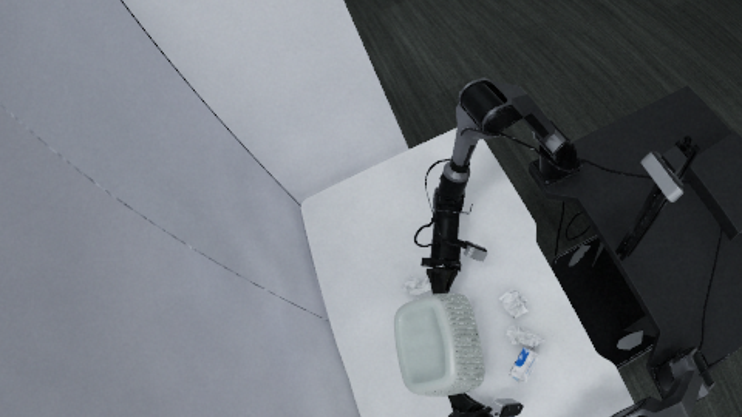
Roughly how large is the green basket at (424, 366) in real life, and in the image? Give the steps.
Physical size ≈ 16.2 cm
Edge pixels: (397, 353), (479, 338)
Size in the image = √((479 - 397)² + (353 - 338)²) = 83 px
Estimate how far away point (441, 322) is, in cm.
68.2
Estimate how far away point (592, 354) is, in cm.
77.2
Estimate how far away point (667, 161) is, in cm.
47.4
